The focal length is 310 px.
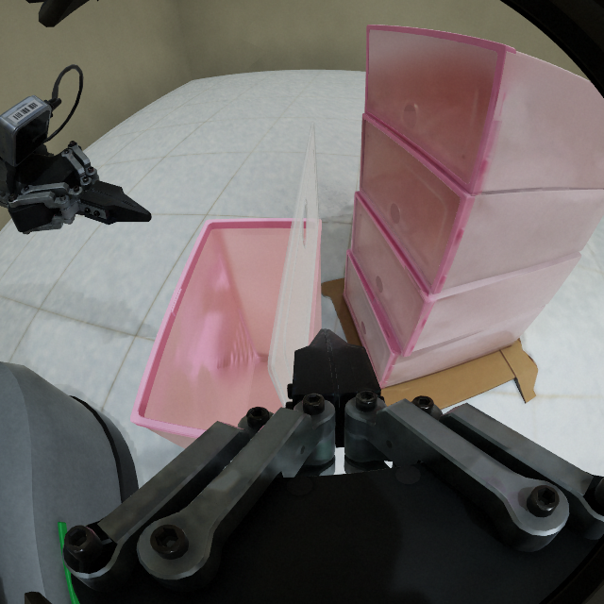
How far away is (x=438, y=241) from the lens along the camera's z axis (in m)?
0.253

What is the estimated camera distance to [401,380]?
18.34 inches

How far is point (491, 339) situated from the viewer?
0.442 m

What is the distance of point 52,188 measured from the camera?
167mm

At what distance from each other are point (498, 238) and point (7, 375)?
548mm

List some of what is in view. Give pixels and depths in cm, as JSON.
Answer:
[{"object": "pink box", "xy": [460, 91], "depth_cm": 16.4}]

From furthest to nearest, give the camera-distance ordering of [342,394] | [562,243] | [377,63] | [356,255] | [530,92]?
[356,255]
[562,243]
[377,63]
[530,92]
[342,394]

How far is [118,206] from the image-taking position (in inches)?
7.46

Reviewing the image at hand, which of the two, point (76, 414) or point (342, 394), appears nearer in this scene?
point (342, 394)

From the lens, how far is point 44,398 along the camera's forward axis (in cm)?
24.9

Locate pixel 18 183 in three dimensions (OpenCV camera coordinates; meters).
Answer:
(-0.232, -0.097, 0.162)

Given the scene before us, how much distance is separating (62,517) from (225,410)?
0.238 m

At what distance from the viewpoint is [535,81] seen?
12.4 cm

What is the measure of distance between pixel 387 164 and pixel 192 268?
0.764 ft

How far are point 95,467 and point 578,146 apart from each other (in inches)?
23.63

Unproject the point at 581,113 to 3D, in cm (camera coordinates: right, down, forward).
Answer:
(23.1, -15.6, 14.3)

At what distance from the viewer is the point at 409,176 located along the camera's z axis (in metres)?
0.272

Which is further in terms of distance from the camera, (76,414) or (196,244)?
(76,414)
